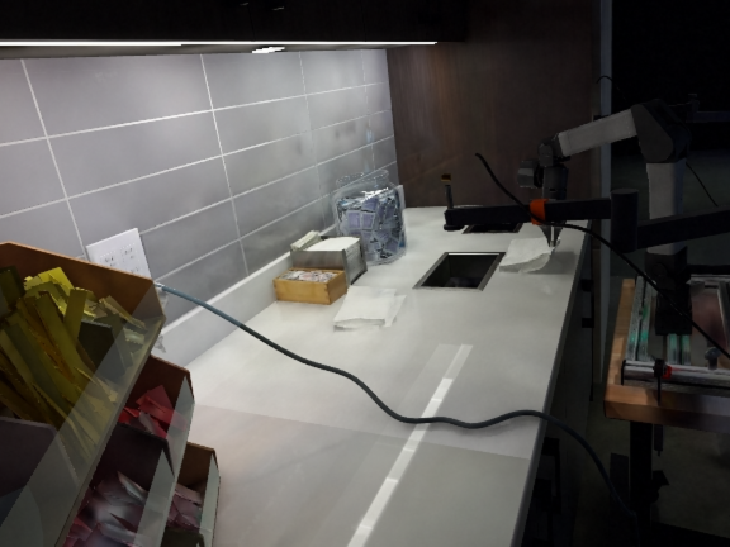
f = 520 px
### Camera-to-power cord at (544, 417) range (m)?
0.79

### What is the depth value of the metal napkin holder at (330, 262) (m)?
1.43

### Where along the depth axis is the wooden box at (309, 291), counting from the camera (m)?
1.36

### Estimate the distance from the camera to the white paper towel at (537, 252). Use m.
1.42

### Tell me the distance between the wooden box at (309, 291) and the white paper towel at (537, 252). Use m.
0.63

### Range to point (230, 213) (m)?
1.29

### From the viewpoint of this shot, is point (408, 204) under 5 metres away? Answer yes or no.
yes

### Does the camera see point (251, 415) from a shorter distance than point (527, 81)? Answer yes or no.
yes

